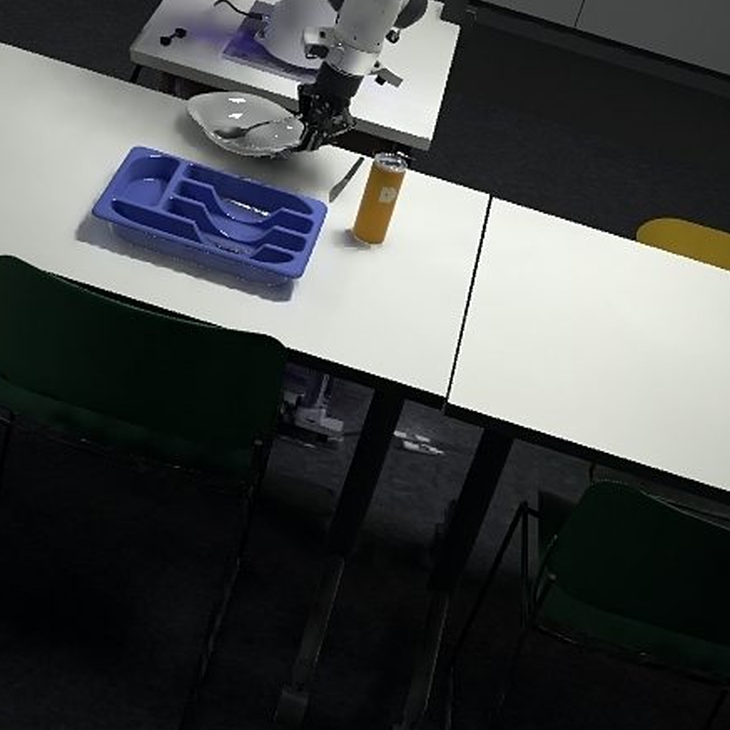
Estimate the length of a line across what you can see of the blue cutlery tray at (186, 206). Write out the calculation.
Physical size ≈ 34.6 cm
Edges: (106, 186), (312, 249)
Size in pixels = √((312 − 106)² + (249 − 186)²) = 215 px
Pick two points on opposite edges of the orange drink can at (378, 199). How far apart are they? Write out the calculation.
Physical size ≈ 15.5 cm
Edges: (365, 243), (392, 155)
Size in pixels = √((392 − 365)² + (243 − 155)²) = 92 px
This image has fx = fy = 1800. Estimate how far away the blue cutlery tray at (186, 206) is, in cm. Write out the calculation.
Distance from the camera = focal length × physical size / size in pixels = 1800 × 34.6 / 215 = 289.7 cm
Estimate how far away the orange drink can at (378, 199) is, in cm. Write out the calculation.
Distance from the camera = focal length × physical size / size in pixels = 1800 × 15.5 / 92 = 303.3 cm
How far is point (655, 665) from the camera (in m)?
2.82
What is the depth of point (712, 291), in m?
3.22
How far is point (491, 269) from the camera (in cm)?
308.3
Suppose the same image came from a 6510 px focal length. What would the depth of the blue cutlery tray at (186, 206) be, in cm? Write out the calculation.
Distance from the camera = focal length × physical size / size in pixels = 6510 × 34.6 / 215 = 1047.7 cm
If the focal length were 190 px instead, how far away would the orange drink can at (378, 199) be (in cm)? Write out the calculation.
Distance from the camera = focal length × physical size / size in pixels = 190 × 15.5 / 92 = 32.0 cm
